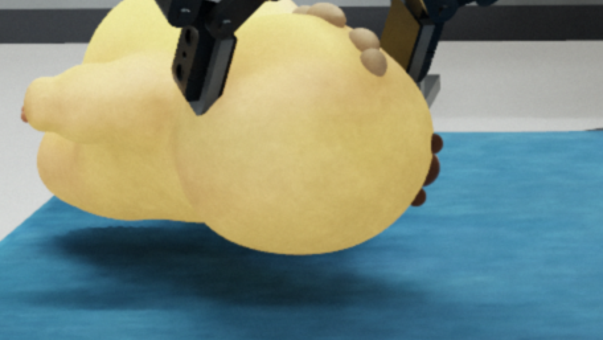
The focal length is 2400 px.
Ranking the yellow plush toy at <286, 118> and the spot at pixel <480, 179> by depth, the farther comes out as the spot at pixel <480, 179>.
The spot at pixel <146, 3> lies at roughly 96.7 cm from the camera.
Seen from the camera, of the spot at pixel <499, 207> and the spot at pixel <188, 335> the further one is the spot at pixel <499, 207>.
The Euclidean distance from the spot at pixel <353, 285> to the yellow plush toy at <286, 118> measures 10.2 cm.
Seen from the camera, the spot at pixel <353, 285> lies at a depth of 94.5 cm.
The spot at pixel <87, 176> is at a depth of 97.6 cm.
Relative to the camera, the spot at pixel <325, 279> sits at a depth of 95.4 cm.
